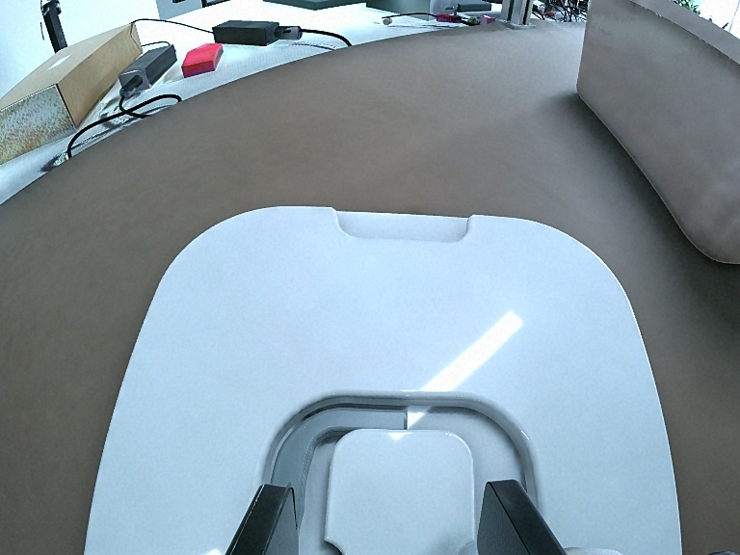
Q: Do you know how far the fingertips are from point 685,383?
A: Distance from the fingertips to point 685,383: 6.8 inches.
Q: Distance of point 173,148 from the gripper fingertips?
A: The distance separating point 173,148 from the fingertips is 11.4 inches.
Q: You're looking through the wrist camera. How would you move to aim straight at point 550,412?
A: Getting the TCP in line with point 550,412 takes 2.4 inches right and 0.3 inches up.
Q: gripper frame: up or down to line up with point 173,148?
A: For pointing at point 173,148, the required vertical shift in the gripper's own frame is up.
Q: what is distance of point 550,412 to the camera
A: The distance from the camera to point 550,412 comes out to 4.7 inches.
